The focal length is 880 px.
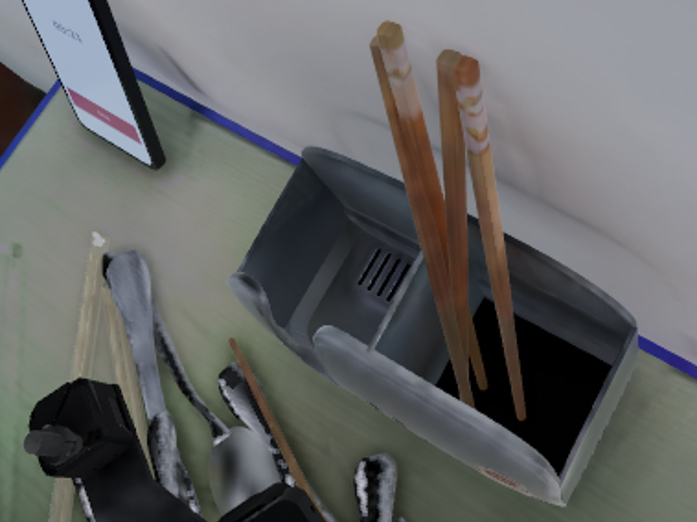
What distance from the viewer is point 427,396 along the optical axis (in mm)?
344

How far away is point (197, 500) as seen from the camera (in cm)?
50.1

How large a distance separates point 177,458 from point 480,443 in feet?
0.727

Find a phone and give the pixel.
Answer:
(76, 35)

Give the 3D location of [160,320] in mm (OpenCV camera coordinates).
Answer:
(-116, 36, 544)

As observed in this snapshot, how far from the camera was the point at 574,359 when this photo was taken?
46.2 cm

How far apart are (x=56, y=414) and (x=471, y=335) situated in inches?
7.69

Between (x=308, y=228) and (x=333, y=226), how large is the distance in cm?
3.0

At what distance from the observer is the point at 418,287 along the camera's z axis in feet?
1.202

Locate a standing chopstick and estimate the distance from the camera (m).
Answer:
[390, 35], 0.260 m

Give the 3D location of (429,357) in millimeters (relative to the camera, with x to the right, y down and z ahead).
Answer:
(39, 46, 438)

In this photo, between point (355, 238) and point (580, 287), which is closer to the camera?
point (580, 287)

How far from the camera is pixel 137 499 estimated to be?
31.1 centimetres

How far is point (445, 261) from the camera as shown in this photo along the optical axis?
36.6cm

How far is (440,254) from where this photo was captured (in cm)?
35.3

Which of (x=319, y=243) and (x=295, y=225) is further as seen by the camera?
(x=319, y=243)

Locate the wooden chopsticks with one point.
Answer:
[434, 263]

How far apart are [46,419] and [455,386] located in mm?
231

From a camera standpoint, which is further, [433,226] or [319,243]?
[319,243]

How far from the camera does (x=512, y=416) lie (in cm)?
46.3
